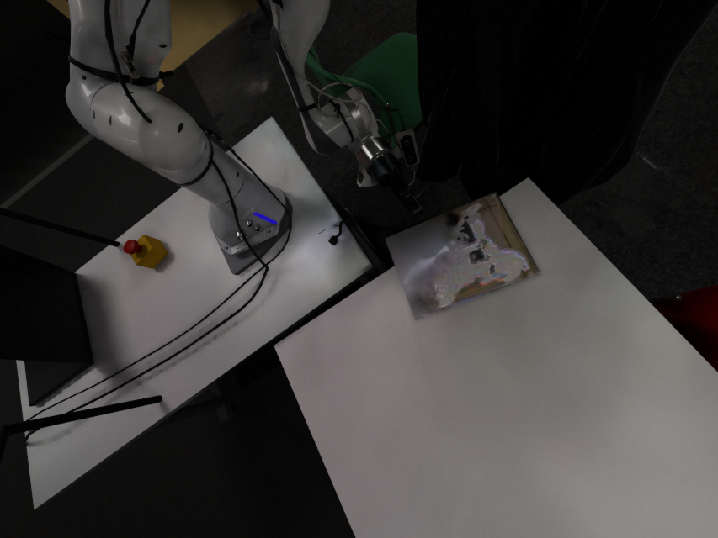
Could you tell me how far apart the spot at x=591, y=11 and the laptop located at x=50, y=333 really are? 1394 millimetres
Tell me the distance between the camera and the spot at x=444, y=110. 773 millimetres
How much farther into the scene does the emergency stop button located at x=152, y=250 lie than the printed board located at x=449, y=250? 210 millimetres
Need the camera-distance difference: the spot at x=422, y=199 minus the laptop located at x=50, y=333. 664 millimetres
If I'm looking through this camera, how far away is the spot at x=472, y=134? 719 millimetres
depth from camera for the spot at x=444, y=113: 783 millimetres
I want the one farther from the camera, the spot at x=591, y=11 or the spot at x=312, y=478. the spot at x=312, y=478
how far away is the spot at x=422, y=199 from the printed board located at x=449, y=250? 906 millimetres
